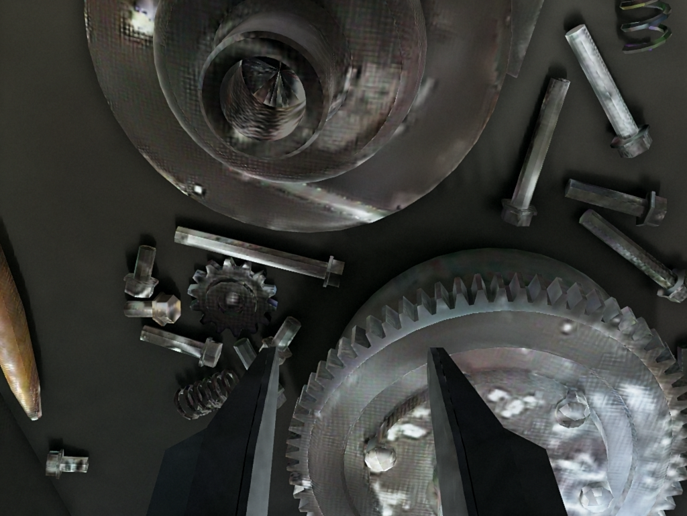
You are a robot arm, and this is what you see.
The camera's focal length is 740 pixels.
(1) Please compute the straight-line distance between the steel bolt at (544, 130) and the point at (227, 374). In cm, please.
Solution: ~13.0cm
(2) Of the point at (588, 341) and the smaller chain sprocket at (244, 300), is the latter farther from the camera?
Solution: yep
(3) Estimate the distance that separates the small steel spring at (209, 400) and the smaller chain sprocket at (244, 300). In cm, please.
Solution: I'd say 3.7cm.
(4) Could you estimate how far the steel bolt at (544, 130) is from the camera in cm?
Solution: Maybe 19.5cm.
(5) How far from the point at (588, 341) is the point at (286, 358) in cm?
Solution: 10.0cm or so.
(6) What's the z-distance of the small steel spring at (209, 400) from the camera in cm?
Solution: Its depth is about 24.0cm.
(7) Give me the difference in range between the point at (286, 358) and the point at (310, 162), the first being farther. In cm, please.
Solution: The gap is 6.7cm.
